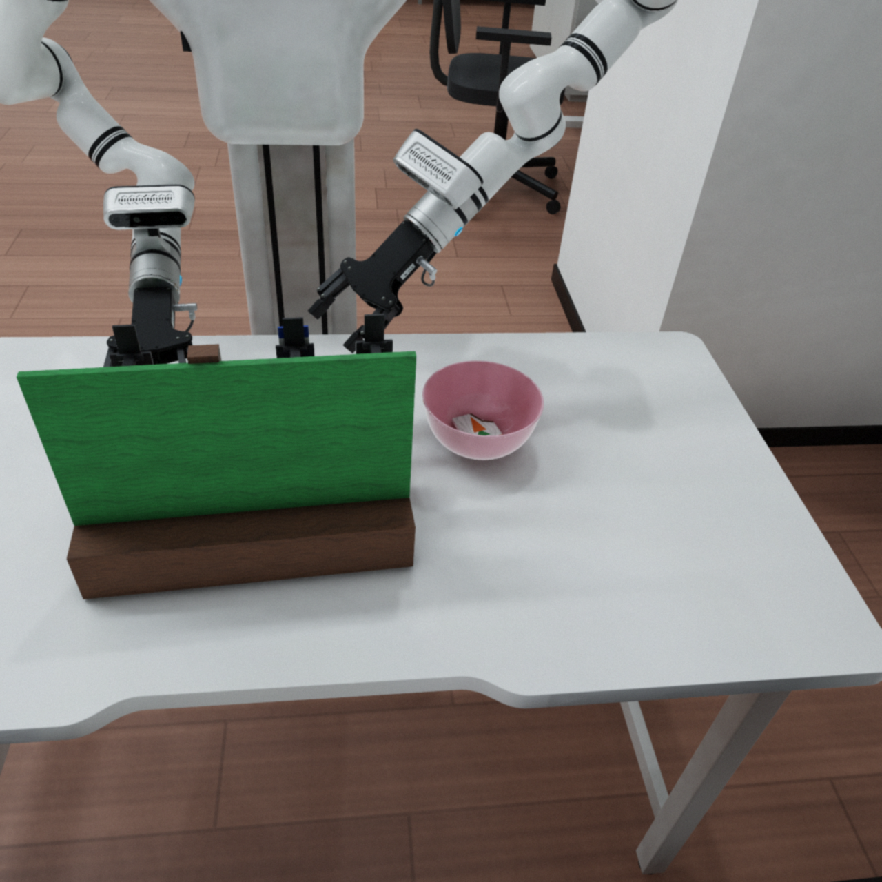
true width of the rack at [295, 504] ... 13.2 inches
nearest pick (the rack at [295, 504], the pink bowl at [492, 398]) ... the rack
